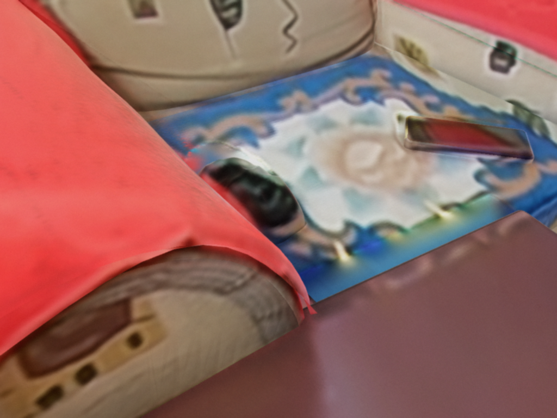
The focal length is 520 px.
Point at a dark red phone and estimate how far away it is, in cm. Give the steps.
Location: (426, 141)
Endpoints: (404, 131), (531, 148)
Apparent size = √((531 − 404)² + (148 − 131)²) = 128 px
Real size ≈ 16.6 cm
Depth = focal length × real size / apparent size = 520 × 16.6 / 128 = 67.4 cm
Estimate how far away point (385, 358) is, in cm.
39.8
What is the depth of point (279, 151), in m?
0.68
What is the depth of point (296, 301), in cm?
40.1
